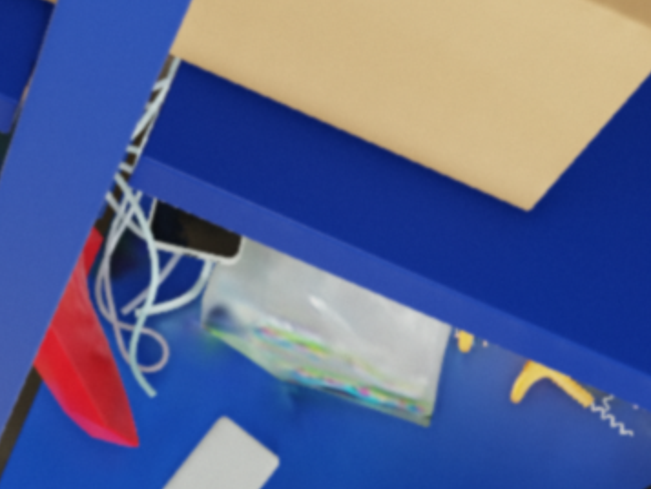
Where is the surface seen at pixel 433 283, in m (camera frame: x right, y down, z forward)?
(0.058, 0.021, 1.376)

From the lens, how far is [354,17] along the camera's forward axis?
1278mm

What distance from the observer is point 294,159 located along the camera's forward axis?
138.1 cm

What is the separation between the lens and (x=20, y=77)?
135.9 cm

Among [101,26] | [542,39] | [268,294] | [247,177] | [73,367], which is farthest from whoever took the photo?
[268,294]

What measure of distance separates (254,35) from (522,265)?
198mm

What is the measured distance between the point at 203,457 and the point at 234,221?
0.638 metres

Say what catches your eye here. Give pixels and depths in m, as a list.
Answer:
- white cables (137, 210): 2.002 m
- white charger (208, 488): 1.995 m

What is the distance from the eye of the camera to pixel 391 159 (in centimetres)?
139.5

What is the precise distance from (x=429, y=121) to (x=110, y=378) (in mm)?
683

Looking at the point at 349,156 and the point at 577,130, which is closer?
the point at 577,130

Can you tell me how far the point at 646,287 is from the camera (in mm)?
1405

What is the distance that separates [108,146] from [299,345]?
822 mm

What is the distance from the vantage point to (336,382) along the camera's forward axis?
2082mm

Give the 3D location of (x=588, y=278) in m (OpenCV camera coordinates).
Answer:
(0.145, 0.019, 1.399)

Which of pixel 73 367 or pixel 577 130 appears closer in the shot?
pixel 577 130

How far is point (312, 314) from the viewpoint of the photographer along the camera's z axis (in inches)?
82.06

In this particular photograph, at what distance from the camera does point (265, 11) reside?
130.4 centimetres
